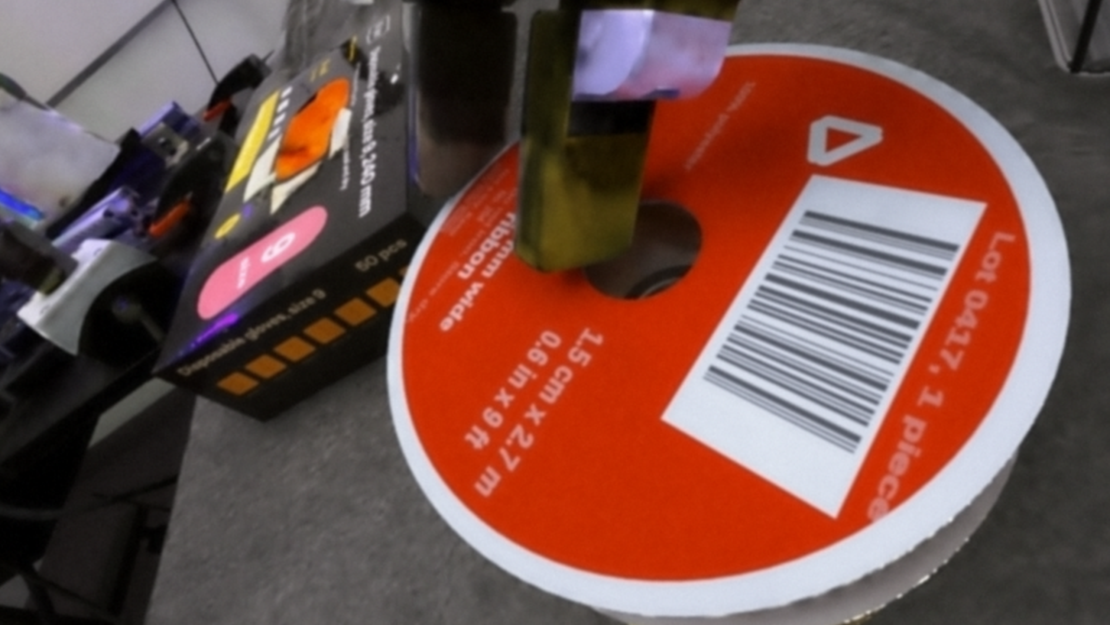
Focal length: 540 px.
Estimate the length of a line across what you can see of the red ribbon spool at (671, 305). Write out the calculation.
Physical size ~ 9.5 cm
Edges: (440, 212), (1020, 447)
Size in pixels = sqrt((1020 - 440)**2 + (447 - 212)**2) = 626 px
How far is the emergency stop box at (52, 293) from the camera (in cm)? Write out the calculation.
Physical size ~ 7.3 cm
Edges: (28, 324), (95, 240)
Size in pixels = sqrt((95 - 28)**2 + (324 - 240)**2) = 107 px
Depth = focal length * physical size / size in pixels = 540 * 7.3 / 107 = 36.8 cm
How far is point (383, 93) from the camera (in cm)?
27.0
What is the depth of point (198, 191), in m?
0.520
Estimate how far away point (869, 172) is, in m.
0.076
